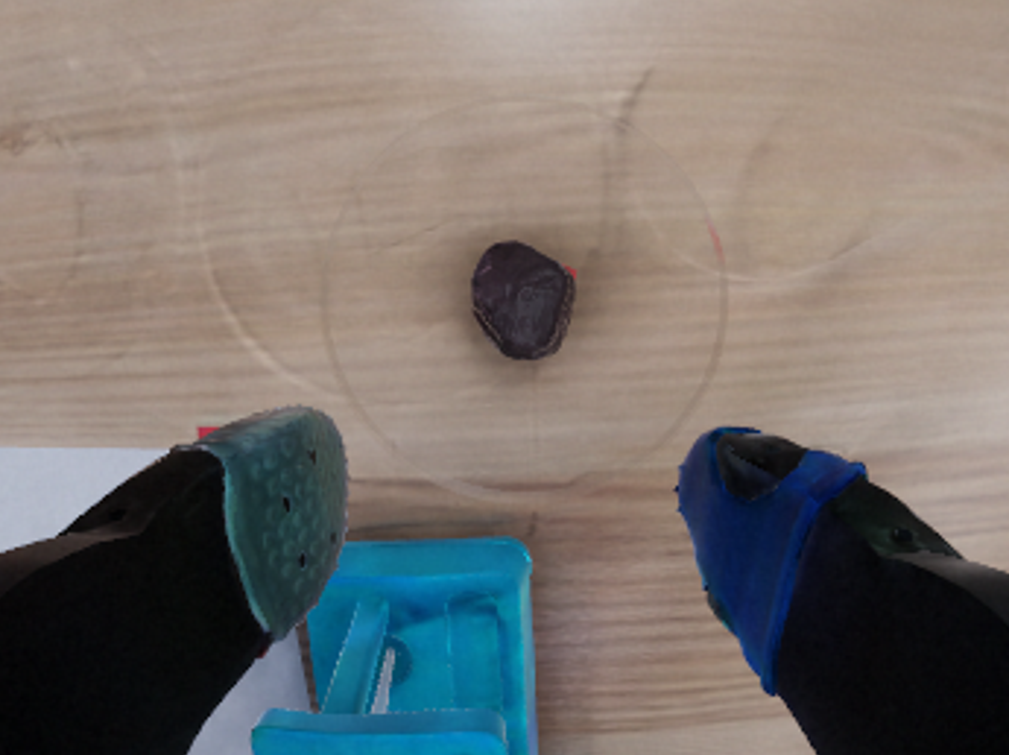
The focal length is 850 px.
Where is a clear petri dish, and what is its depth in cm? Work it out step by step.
Location: (615, 200)
Opposite edges: (319, 298), (728, 298)
Span in pixels = 728 - 319 = 409 px
Actual span ≈ 10.0 cm
Depth = focal length × actual span / span in pixels = 850 × 10.0 / 409 = 20.8 cm
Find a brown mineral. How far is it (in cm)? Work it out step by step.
Location: (507, 314)
Opposite edges: (523, 243), (523, 359)
Span in pixels = 359 - 243 = 116 px
Actual span ≈ 2.6 cm
Depth = focal length × actual span / span in pixels = 850 × 2.6 / 116 = 19.1 cm
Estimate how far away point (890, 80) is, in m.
0.196
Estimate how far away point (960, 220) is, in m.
0.202
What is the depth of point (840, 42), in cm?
19.5
